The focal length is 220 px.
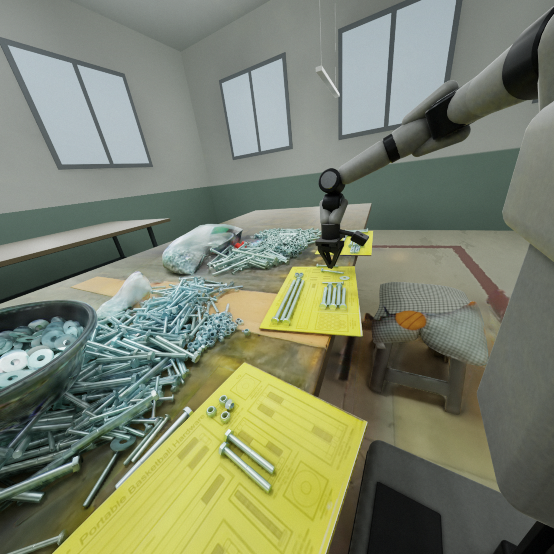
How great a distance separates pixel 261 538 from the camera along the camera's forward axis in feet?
0.688

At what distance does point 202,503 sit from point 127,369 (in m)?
0.281

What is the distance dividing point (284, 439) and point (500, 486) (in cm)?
25.1

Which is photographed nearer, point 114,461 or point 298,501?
point 298,501

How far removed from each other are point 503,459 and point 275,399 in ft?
0.905

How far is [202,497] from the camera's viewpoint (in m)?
0.243

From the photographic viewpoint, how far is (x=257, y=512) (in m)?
0.226

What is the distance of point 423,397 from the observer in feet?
3.490

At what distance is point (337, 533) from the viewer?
2.292 feet

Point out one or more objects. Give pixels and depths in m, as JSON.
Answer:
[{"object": "grey plastic stool", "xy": [379, 364], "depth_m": 1.058}, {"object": "checkered cushion", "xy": [415, 312], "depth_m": 0.928}]

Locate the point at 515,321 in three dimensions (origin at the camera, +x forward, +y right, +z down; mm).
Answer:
(268, 287, 54)

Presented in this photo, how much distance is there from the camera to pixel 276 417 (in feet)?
1.029

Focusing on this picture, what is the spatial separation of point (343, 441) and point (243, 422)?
0.439 feet

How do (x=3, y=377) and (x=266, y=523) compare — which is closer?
(x=266, y=523)

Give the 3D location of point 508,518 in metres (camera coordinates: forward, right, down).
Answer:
(0.548, 0.568, 0.594)

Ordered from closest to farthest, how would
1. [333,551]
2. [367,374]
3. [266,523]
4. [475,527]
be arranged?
[266,523]
[475,527]
[333,551]
[367,374]

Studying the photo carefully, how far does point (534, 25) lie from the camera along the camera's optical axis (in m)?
0.252

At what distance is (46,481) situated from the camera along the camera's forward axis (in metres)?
0.274
